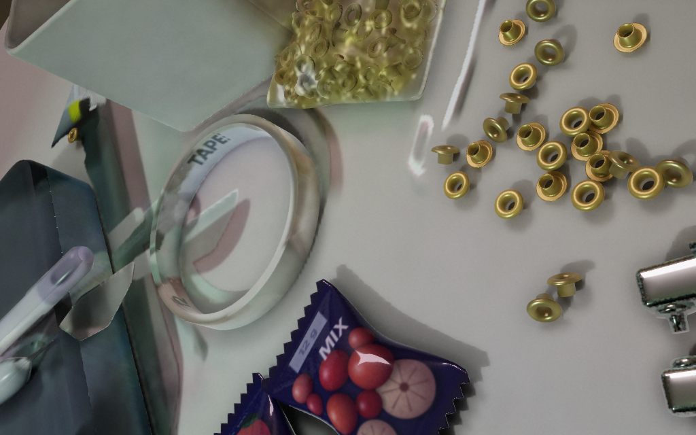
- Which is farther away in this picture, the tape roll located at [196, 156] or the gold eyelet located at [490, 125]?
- the tape roll
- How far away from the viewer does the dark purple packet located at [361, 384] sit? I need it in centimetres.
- 19.2 cm
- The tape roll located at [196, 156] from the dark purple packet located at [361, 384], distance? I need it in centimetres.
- 13.2 cm
